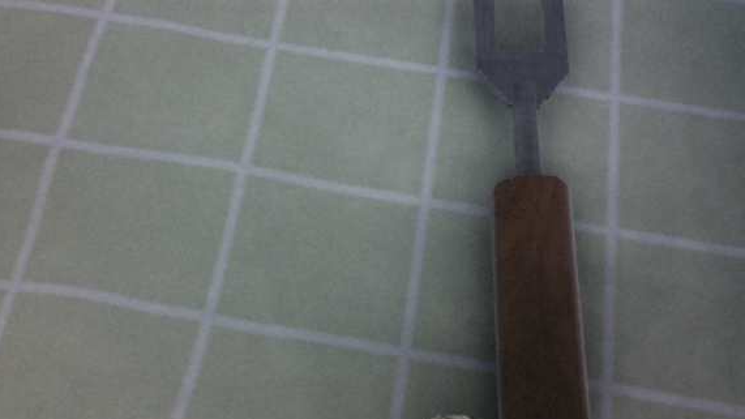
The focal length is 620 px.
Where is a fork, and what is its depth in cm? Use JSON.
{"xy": [525, 285], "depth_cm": 13.3}
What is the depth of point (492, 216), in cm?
14.8
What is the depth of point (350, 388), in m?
0.142
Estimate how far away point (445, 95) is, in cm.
16.7
